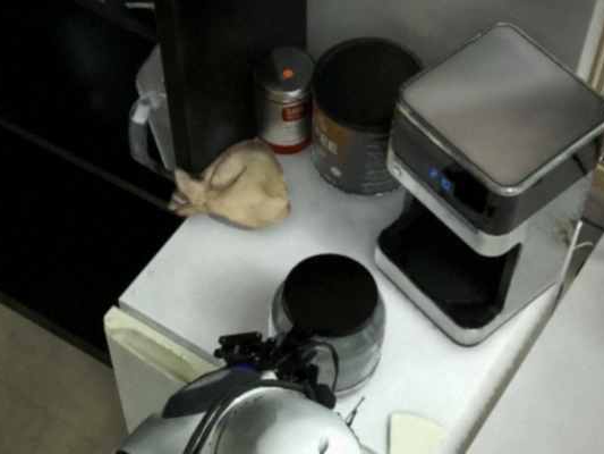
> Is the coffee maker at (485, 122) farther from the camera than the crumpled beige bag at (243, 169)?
No
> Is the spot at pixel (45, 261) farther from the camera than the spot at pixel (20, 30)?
Yes
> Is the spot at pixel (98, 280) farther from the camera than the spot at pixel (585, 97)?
Yes
